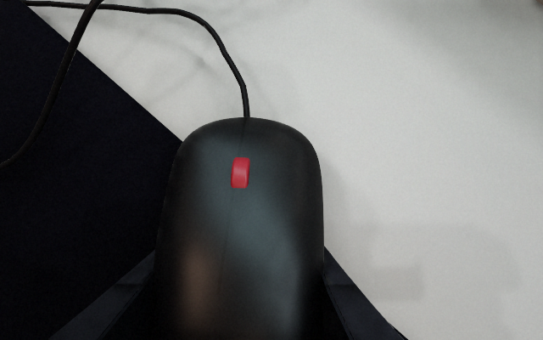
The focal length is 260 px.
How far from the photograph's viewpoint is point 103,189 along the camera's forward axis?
0.127 metres

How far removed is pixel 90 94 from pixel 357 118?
0.137m

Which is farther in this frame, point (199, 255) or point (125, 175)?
point (125, 175)

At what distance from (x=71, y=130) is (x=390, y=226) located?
16.4cm

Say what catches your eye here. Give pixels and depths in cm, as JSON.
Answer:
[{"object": "black computer mouse", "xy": [253, 286], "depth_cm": 7.5}, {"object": "black cable", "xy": [87, 16], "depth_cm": 9.7}]

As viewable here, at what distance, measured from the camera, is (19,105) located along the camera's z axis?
132 millimetres

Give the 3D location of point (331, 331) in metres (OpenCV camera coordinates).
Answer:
(0.017, 0.046, 0.075)

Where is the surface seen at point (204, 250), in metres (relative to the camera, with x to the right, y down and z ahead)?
(-0.020, 0.024, 0.078)

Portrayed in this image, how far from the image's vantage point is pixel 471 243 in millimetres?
125

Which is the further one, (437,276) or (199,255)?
(437,276)

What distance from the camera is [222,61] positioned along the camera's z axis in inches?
5.52

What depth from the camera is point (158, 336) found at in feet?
0.242

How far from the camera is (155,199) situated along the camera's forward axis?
0.126m

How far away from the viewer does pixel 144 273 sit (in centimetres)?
8.1

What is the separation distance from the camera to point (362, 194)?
12.9 centimetres

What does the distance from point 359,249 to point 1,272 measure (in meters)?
0.167

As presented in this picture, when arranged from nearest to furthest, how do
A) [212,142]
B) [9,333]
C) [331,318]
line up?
[331,318], [212,142], [9,333]

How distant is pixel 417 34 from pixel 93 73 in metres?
0.172
